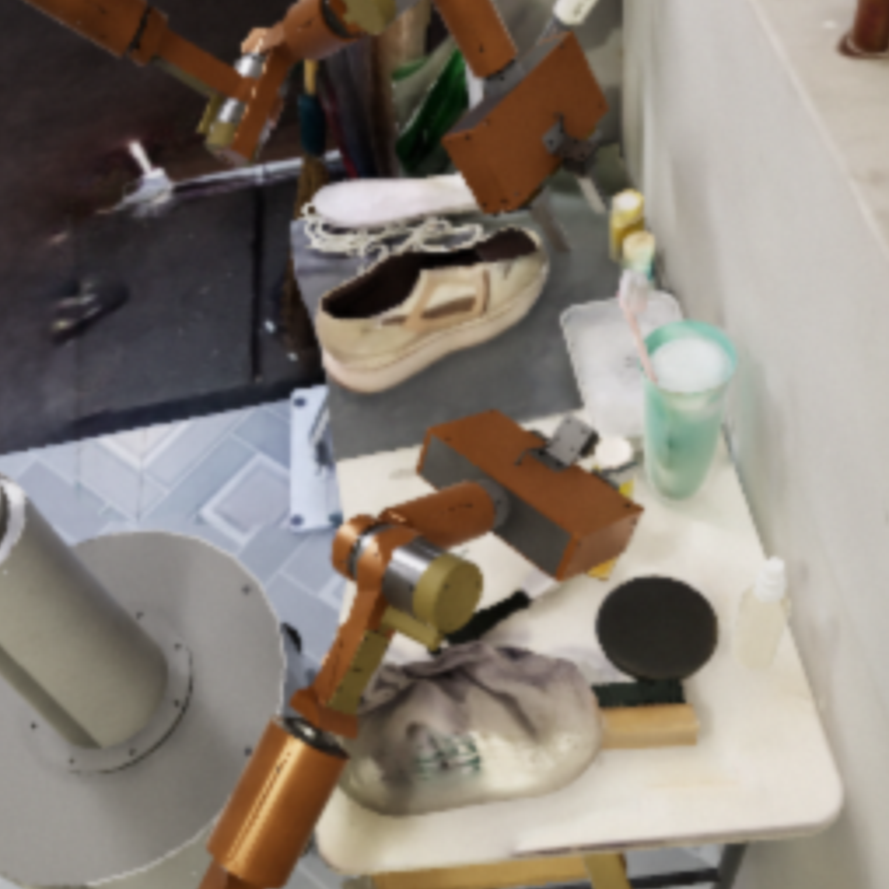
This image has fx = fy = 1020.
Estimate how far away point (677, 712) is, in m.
0.801
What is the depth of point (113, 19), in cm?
106.3
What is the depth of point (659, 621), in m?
0.853
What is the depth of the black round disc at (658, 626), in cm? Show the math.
Real size ≈ 9.8 cm
Opposite edges: (595, 632), (717, 622)
Size in pixels = √((717 - 595)² + (632 - 622)²) = 122 px
Distance = focal length × real size / size in pixels = 1020 × 9.8 / 122 = 81.9 cm
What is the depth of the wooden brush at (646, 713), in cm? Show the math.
Real size ≈ 6.8 cm
Opposite edges: (602, 717), (692, 710)
Size in pixels = √((692 - 602)² + (717 - 710)²) = 90 px
Distance = focal length × real size / size in pixels = 1020 × 6.8 / 90 = 77.1 cm
